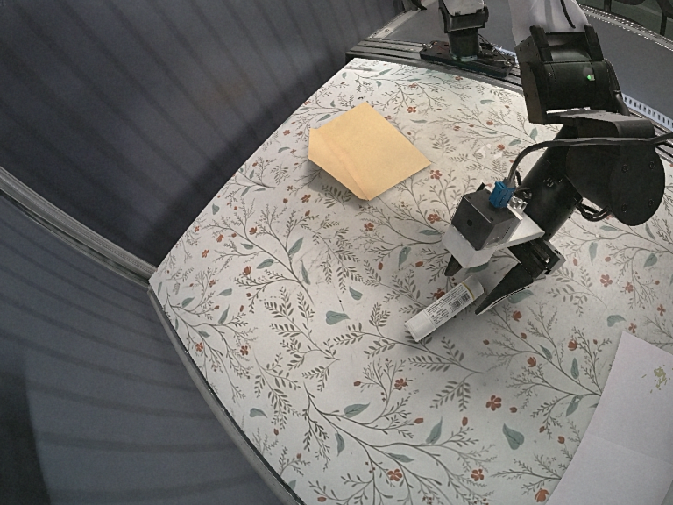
Question: How far back from pixel x=108, y=398 is the yellow envelope at pixel x=351, y=152 along the optical axis, in m?
Answer: 0.249 m

Question: Give me the direct distance from pixel x=108, y=398 to pixel x=130, y=76. I need it in m.
Answer: 0.496 m

Question: Depth-wise, pixel x=130, y=76 or the white glue stick at pixel x=434, y=313: which comes first?
Answer: the white glue stick at pixel x=434, y=313

Question: Which is nearer in depth, pixel x=104, y=225 or pixel x=348, y=417?
Answer: pixel x=348, y=417

Question: i need the depth for pixel x=330, y=494
I need it in m.
Answer: 0.284 m

Question: Is pixel x=252, y=182 more remote from the camera than pixel x=14, y=254? Return a boolean.
Answer: true

Question: how far is the white glue stick at pixel x=434, y=313 from pixel x=104, y=225 in real life
I need it in m.
Answer: 0.607 m

